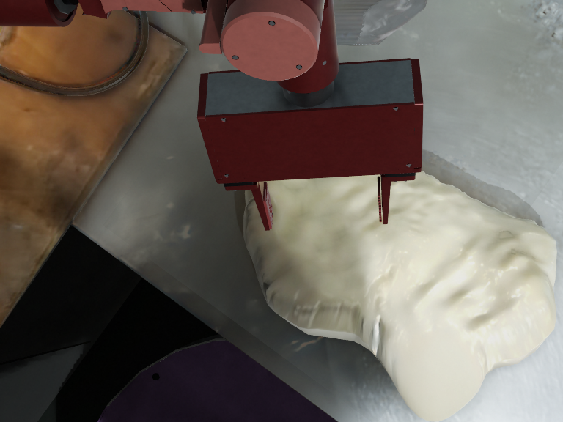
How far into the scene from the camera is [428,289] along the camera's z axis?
96.5 centimetres

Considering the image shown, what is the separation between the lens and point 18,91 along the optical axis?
1098mm

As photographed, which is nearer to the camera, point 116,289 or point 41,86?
point 41,86

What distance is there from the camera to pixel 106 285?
5.300ft

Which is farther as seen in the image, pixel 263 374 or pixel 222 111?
pixel 263 374

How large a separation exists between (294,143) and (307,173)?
3.8 centimetres

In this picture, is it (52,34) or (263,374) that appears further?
(263,374)

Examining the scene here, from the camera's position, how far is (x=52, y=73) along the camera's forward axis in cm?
109.8

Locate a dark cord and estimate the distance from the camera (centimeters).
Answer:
(62, 90), 108.4 centimeters

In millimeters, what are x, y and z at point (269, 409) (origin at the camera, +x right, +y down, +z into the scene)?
(-20, 335, 1550)

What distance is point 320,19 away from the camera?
50.6 centimetres

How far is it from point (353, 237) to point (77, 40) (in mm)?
416

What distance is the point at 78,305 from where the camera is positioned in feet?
5.001

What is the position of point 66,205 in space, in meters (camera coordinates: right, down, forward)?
(-0.253, -0.006, 1.085)

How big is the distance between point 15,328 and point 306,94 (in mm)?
771

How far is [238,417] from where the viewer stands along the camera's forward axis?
1552 mm

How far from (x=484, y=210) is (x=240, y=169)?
0.385 meters

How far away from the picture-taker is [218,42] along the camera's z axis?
1.648 feet
